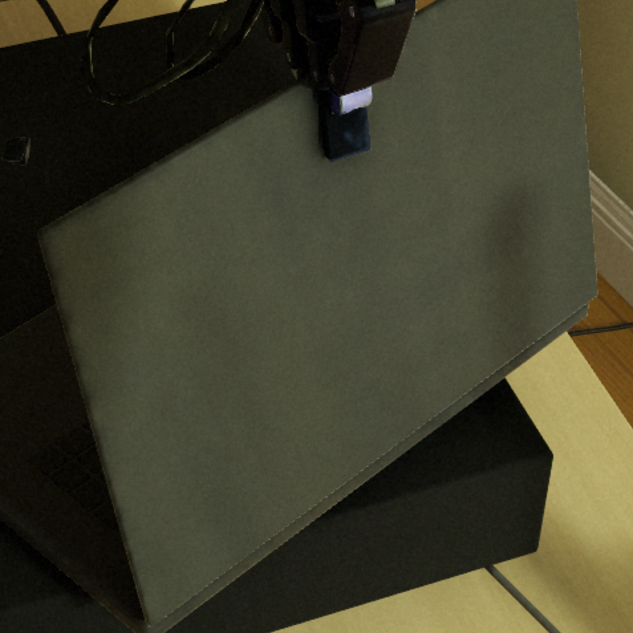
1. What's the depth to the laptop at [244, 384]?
0.869 meters
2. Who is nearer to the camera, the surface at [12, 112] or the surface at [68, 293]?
the surface at [68, 293]
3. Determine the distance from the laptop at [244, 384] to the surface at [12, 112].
0.435 meters
